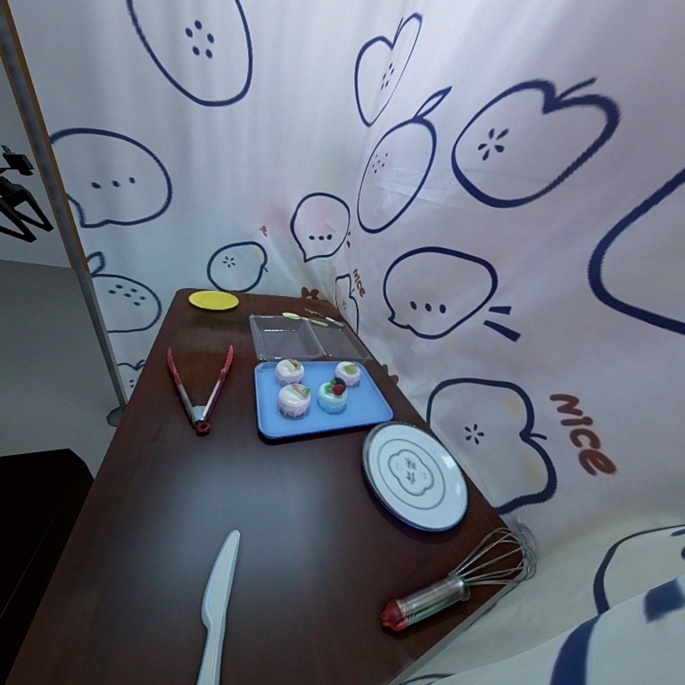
Q: Give me the range from the camera to the pink cupcake at (294, 406). I need it in cm. Number only.
A: 46.7
Q: Depth to the whisk at (443, 598), please. I need it in cm. Number only.
A: 28.7
Q: What depth would a depth sensor at the camera report for the white knife at (215, 584), in cm? Number only.
A: 26.4
Q: How far into the scene is the clear plastic takeout box at (339, 339), counting from the camera, in cm? Number only.
A: 80.3
Q: Depth estimate for the white plate at (416, 462), please. I need it in cm. Number only.
A: 46.4
Q: Check which of point (132, 387) and point (569, 70) is farther from the camera.
A: point (132, 387)
Q: what is distance between the clear plastic takeout box at (339, 339) and the white plate at (416, 462)
I need it in cm. Number only.
A: 45.1
Q: Tell me how far into the scene point (178, 228) sits, measured from the camera. I need it in cm. Number only.
A: 74.6
